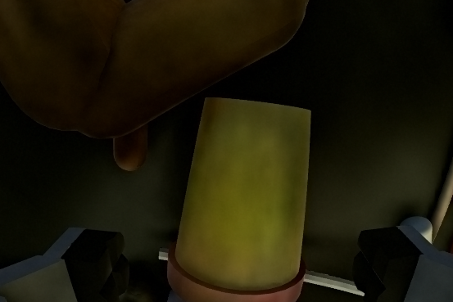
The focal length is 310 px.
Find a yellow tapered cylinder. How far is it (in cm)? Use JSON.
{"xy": [239, 278], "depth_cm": 7.7}
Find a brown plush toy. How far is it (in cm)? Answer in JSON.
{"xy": [124, 49], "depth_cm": 6.8}
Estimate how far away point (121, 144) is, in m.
0.095
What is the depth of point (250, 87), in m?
0.106
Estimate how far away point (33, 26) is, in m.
0.058
